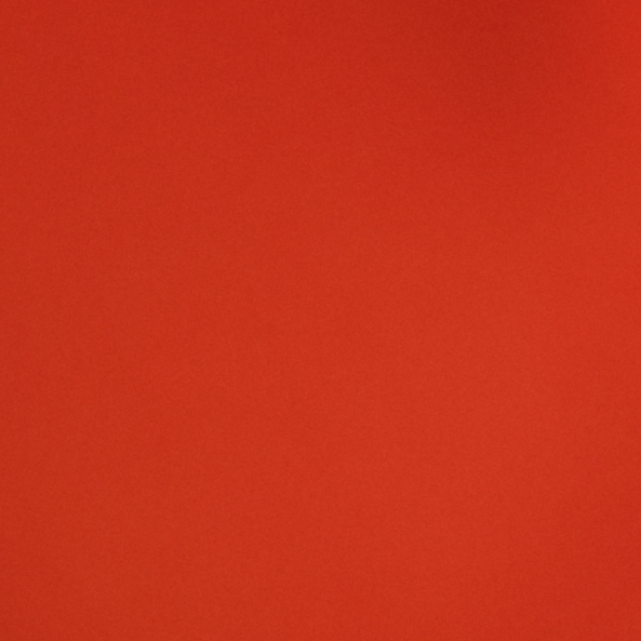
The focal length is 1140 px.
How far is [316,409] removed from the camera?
7.7 cm

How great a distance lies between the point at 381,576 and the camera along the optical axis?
73mm

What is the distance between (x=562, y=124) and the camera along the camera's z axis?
83 millimetres

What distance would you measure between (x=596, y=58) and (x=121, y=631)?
2.08 inches

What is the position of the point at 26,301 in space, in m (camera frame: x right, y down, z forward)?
(-0.021, -0.001, 0.082)

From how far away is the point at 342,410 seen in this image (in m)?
0.077

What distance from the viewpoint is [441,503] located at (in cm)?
7.5

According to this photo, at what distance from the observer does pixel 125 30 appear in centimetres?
8.9

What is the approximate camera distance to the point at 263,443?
0.077m

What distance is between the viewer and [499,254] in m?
0.080

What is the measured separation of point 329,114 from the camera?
0.085 meters

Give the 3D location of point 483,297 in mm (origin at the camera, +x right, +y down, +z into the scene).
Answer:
(11, -2, 79)

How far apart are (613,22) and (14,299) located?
49mm

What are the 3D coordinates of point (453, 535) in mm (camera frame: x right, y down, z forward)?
(9, 14, 74)

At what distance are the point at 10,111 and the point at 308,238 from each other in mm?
25
